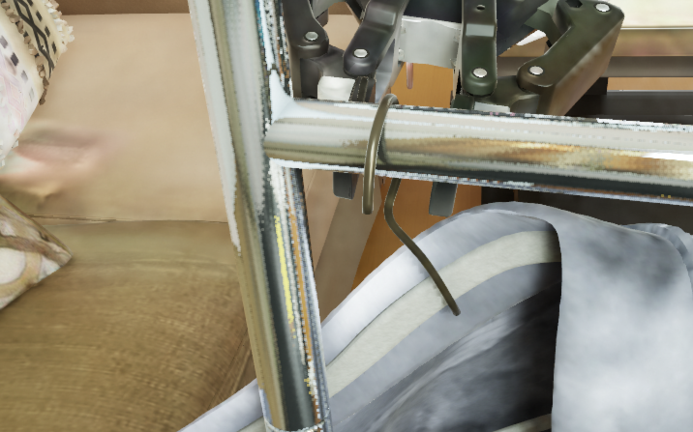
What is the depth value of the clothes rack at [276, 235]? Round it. 25 cm.
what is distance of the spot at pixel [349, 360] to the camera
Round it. 32 cm.
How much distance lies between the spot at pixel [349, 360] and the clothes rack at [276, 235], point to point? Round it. 9 cm.
